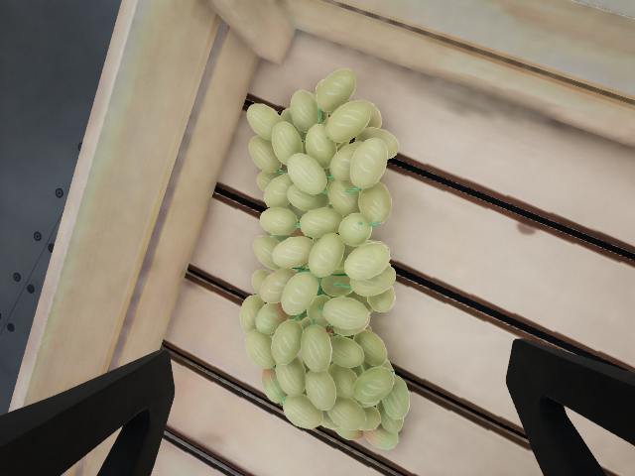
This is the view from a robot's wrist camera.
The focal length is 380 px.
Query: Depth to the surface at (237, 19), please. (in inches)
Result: 8.5 in
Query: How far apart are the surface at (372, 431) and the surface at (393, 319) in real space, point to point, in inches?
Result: 3.2 in
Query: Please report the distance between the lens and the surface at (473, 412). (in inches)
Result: 11.2 in
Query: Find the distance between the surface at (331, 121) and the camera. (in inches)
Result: 8.6 in
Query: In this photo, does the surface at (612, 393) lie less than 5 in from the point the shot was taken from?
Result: yes
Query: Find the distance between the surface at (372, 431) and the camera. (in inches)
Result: 10.9 in
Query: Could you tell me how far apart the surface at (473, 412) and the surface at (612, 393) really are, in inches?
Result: 9.8 in
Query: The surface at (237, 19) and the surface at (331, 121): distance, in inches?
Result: 3.0 in
